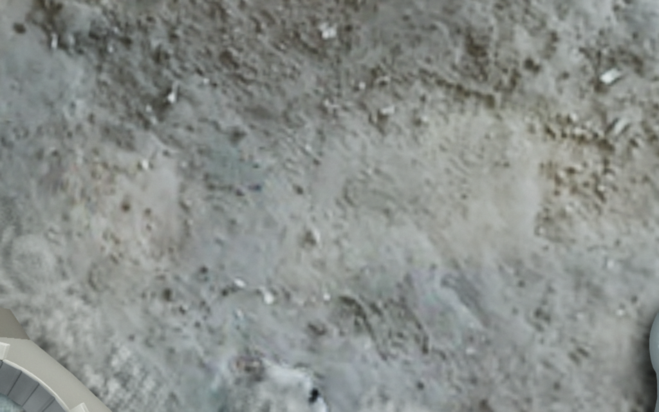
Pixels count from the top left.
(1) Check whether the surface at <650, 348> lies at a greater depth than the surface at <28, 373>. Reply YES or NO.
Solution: YES
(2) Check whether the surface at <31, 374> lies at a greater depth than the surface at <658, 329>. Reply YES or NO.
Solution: NO
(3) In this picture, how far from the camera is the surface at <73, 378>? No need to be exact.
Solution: about 0.24 m
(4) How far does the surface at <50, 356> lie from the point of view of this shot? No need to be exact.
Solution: about 0.24 m
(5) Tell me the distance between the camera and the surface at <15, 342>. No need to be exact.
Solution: about 0.23 m
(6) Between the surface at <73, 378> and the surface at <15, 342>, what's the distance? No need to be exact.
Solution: about 0.03 m
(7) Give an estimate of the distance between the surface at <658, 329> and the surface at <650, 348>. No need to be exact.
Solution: about 0.01 m
